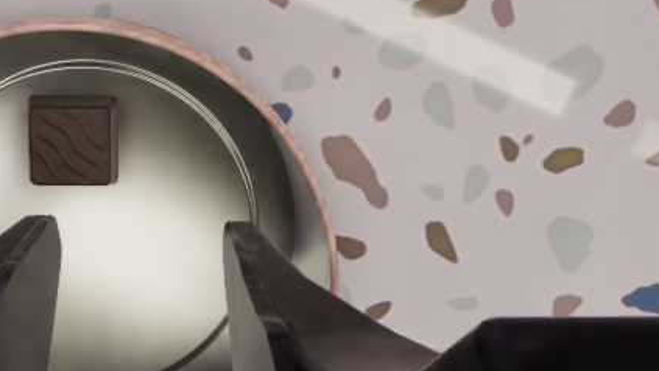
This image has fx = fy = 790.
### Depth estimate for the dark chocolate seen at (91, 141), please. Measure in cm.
about 22.4 cm

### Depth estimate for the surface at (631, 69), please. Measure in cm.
about 28.1 cm

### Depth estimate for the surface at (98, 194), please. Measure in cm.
about 24.1 cm

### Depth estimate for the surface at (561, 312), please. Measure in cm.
about 29.3 cm

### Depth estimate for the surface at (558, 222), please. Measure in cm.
about 28.6 cm

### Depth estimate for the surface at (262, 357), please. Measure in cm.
about 9.4 cm

